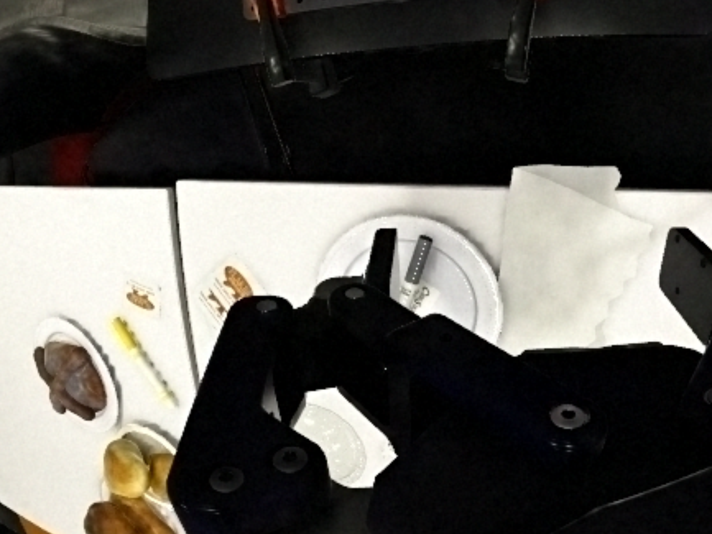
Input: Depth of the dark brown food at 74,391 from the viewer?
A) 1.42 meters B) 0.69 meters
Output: B
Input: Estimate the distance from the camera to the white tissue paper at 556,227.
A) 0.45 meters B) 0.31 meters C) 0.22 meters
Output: A
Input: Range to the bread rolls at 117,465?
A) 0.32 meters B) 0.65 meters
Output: B
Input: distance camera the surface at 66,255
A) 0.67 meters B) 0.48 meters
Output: A
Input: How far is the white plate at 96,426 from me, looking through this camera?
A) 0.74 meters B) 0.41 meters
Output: A
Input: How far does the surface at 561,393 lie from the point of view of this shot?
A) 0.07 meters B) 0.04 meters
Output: A
